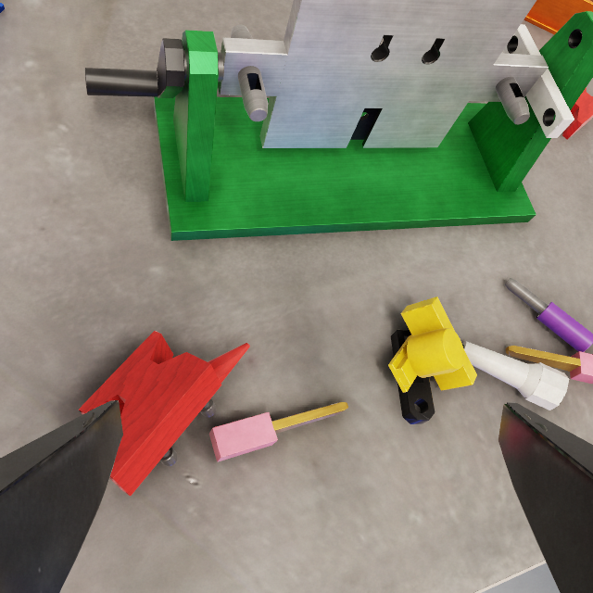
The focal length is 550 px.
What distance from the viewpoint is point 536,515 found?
110 mm

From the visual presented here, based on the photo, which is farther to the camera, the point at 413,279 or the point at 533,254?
the point at 533,254

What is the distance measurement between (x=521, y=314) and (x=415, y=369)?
0.11 m

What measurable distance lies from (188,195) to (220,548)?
0.19m

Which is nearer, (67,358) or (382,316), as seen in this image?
(67,358)

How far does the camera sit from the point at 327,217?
0.34 metres

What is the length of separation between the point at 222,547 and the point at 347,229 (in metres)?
0.20

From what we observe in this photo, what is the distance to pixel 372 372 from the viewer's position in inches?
12.36

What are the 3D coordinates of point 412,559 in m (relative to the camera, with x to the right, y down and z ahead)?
(0.058, 0.131, 0.274)

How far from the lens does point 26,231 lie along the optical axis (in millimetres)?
303

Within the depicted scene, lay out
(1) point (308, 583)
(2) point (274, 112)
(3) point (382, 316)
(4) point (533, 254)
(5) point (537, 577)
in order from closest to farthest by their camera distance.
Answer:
(1) point (308, 583) < (2) point (274, 112) < (3) point (382, 316) < (4) point (533, 254) < (5) point (537, 577)

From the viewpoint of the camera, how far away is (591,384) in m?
0.35

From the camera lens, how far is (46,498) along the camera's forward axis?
9.7 centimetres

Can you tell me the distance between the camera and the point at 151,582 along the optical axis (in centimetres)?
24.4

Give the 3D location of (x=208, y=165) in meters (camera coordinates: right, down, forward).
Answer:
(-0.049, -0.073, 0.306)

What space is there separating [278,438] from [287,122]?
0.584 ft

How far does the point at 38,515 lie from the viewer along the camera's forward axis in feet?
0.31
